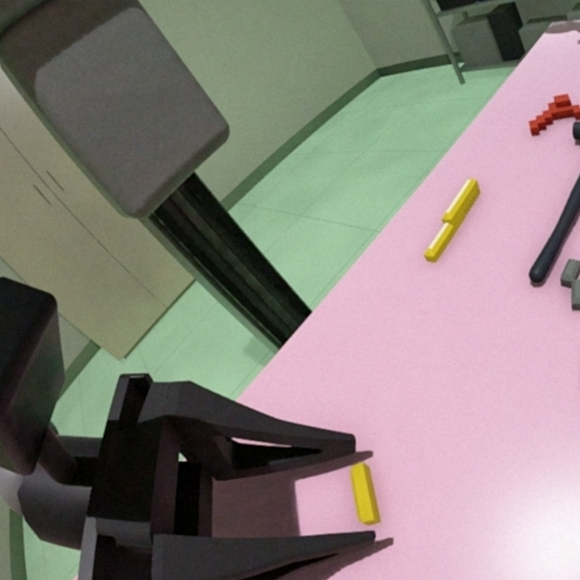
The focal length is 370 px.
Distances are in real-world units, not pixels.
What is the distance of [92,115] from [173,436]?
339 millimetres

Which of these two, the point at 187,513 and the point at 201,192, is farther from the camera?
the point at 201,192

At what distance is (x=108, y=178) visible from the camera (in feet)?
1.16

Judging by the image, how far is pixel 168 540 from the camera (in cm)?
9.8

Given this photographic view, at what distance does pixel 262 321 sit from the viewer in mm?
643

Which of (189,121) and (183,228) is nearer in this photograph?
(189,121)

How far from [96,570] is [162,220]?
0.47m

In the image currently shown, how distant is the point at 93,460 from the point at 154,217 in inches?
17.31

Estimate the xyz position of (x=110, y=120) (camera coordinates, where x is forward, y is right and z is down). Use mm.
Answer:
(336, -195, -173)

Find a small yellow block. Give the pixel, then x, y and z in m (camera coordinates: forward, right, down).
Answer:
(357, 471), at (0.155, 0.029, 0.083)

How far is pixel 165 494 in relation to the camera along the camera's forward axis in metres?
0.12

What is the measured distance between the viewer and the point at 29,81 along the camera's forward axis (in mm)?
276

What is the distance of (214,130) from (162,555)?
0.42m

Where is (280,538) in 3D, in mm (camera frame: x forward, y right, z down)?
(108, -5, 85)

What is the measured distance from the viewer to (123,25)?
1.021 feet

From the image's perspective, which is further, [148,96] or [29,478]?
[148,96]

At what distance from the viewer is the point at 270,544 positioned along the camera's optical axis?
0.11 m

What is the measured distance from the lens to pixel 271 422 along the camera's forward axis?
0.478 ft
